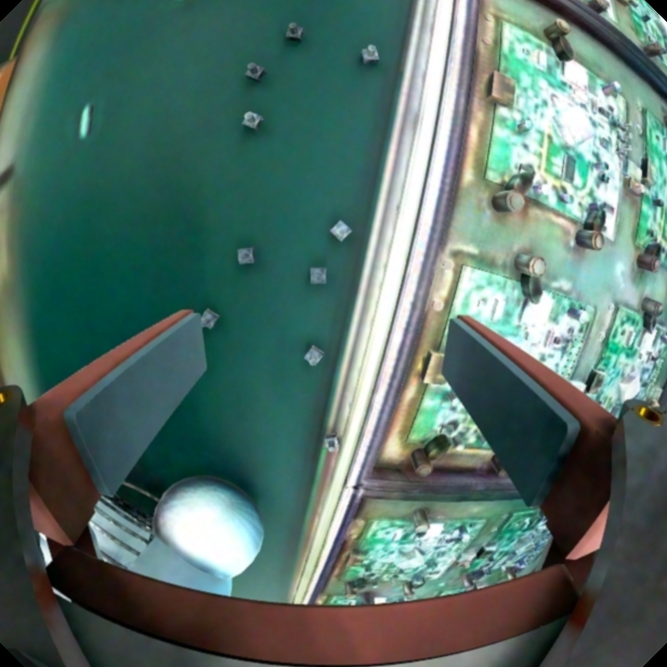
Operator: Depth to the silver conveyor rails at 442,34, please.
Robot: 88 mm
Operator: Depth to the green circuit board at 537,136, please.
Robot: 110 mm
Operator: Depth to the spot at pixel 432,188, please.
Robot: 112 mm
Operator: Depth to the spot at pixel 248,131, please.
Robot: 109 mm
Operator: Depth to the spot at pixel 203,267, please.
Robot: 128 mm
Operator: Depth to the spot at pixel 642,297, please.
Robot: 136 mm
